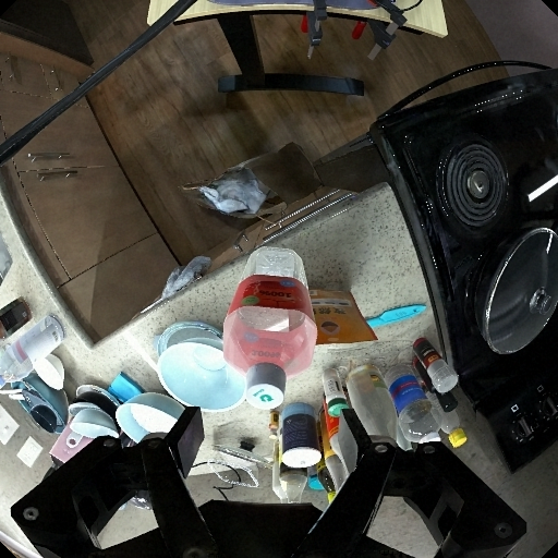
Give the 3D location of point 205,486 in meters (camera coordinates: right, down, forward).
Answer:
(-0.258, 0.727, 0.700)

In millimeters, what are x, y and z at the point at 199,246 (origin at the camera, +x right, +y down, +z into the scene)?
(-410, -167, 1323)

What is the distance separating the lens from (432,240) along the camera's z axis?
0.385 m

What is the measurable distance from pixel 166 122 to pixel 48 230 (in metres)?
0.832

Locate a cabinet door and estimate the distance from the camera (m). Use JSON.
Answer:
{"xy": [72, 222], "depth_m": 0.676}

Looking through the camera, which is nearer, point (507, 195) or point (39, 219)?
point (507, 195)

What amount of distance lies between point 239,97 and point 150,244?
32.04 inches

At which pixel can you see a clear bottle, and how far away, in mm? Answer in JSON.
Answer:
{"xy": [400, 377], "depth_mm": 513}

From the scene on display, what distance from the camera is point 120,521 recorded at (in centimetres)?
61.4

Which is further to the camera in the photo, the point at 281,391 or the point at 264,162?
the point at 264,162

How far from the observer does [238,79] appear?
93.1 centimetres

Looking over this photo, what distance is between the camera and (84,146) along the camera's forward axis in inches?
32.90

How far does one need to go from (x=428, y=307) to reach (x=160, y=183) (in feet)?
4.213

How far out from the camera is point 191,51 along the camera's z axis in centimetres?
93.8

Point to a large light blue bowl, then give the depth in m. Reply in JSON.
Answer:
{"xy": [173, 411], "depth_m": 0.516}

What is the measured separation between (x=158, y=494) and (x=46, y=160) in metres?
1.075

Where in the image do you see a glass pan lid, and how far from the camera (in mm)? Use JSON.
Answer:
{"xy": [535, 276], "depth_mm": 313}

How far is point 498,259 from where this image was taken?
1.120 ft

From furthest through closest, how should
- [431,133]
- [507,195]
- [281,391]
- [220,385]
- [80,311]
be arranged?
[80,311] > [220,385] > [507,195] > [431,133] > [281,391]

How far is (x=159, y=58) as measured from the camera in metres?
0.939

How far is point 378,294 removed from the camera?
0.487 metres
